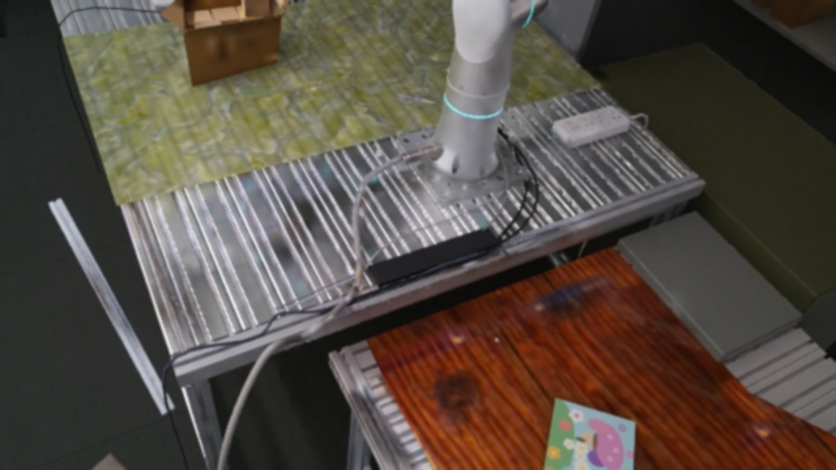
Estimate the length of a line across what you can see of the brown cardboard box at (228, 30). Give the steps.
Actual span ≈ 23.3 cm
Edge pixels: (184, 43), (284, 15)
Span in pixels = sqrt((284 - 184)^2 + (43 - 15)^2) = 104 px
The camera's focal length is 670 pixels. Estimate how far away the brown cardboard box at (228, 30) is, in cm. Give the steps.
Depth = focal length * actual span / span in pixels = 670 * 23.3 / 104 = 150.1 cm
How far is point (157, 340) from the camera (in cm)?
196.4
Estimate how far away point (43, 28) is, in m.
2.913
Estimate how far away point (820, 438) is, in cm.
125.2
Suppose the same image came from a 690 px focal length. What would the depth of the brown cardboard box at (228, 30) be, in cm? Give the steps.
Depth = focal length * actual span / span in pixels = 690 * 23.3 / 104 = 154.6 cm
